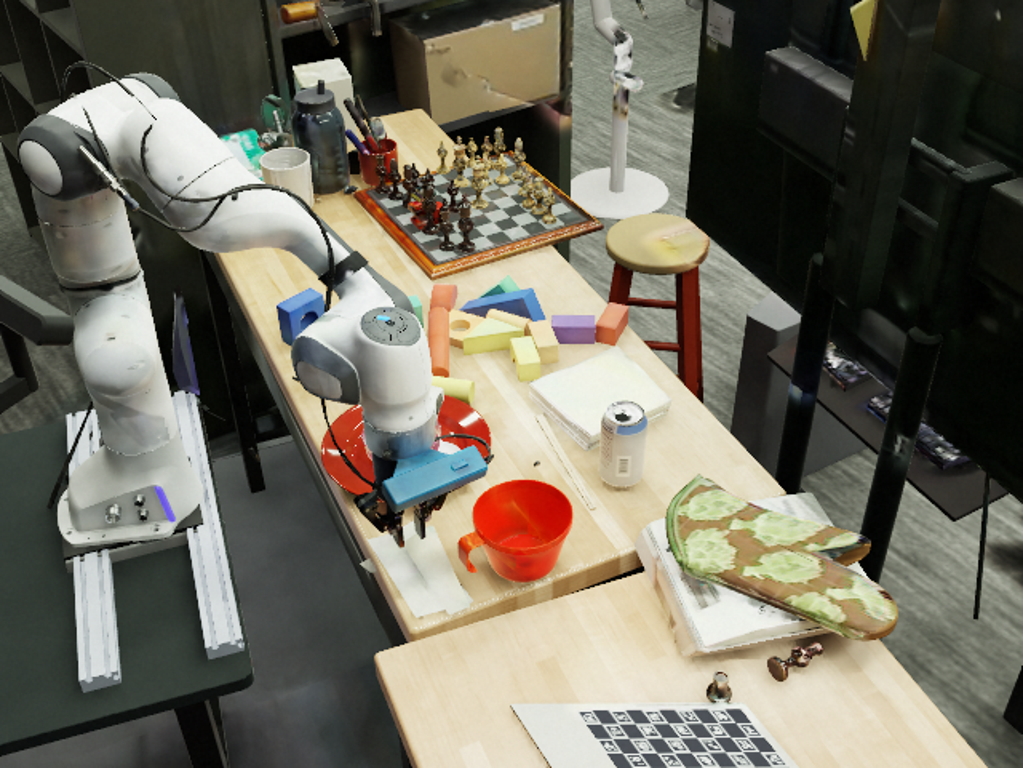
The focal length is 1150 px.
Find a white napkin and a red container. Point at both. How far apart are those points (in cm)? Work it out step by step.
White napkin: pixel (440, 584), depth: about 152.5 cm
Red container: pixel (517, 525), depth: about 160.1 cm
Gap across the image: about 12.3 cm
Depth gap = 160.1 - 152.5 = 7.6 cm
Total distance = sqrt(gap across the image^2 + depth gap^2) = sqrt(12.3^2 + 7.6^2) = 14.5 cm
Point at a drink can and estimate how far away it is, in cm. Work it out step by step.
Location: (627, 453)
Edge pixels: (619, 486), (626, 400)
Size in the image = sqrt((626 - 619)^2 + (486 - 400)^2) = 86 px
Actual size: about 12.6 cm
Depth = focal length * actual size / size in the image = 1150 * 12.6 / 86 = 168.5 cm
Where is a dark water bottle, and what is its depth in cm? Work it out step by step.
Location: (328, 135)
Edge pixels: (316, 115), (325, 194)
Size in the image = sqrt((325 - 316)^2 + (194 - 115)^2) = 80 px
Actual size: about 16.9 cm
Depth = focal length * actual size / size in the image = 1150 * 16.9 / 80 = 242.9 cm
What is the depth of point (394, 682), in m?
1.41
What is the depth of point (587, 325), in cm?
195.3
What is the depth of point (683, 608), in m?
1.47
